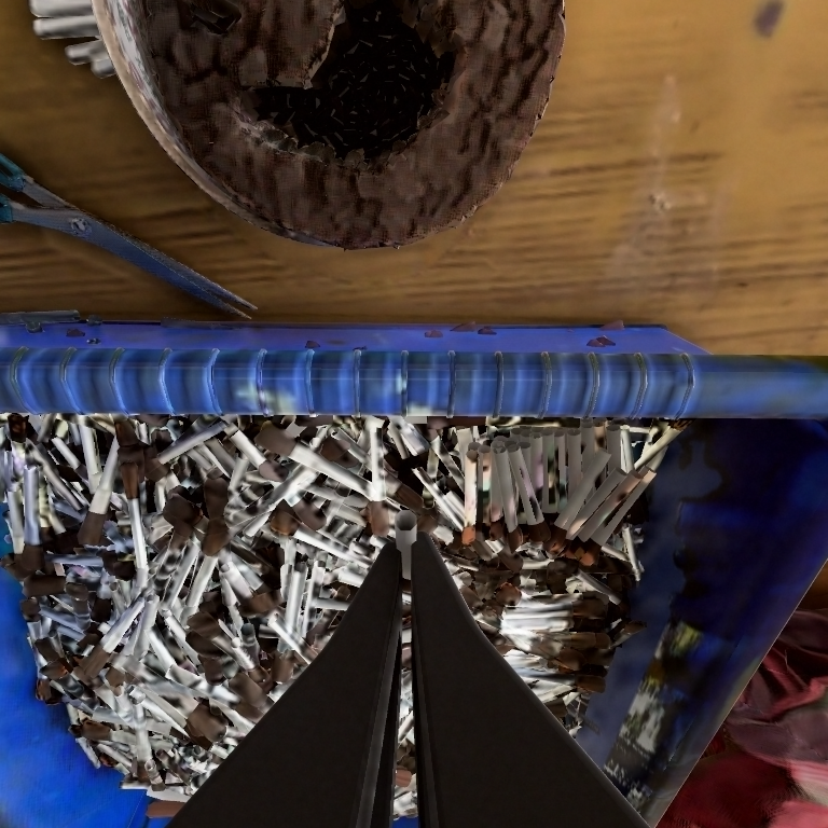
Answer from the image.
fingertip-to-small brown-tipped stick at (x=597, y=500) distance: 7.1 centimeters
